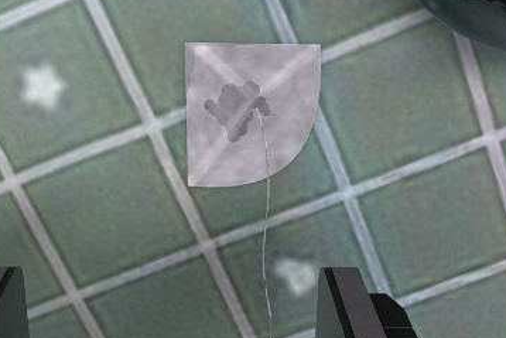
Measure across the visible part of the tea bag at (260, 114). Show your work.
Actual size ≈ 4.0 cm
Edges: (186, 114), (316, 114)
Size in the image = 316 - 186 = 130 px
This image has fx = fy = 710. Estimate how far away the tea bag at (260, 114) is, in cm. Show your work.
Depth = focal length × actual size / size in the image = 710 × 4.0 / 130 = 21.8 cm
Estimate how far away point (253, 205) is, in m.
0.233
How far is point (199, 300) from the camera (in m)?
0.245
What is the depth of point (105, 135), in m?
0.225
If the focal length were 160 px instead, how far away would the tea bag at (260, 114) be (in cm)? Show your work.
Depth = focal length × actual size / size in the image = 160 × 4.0 / 130 = 4.9 cm
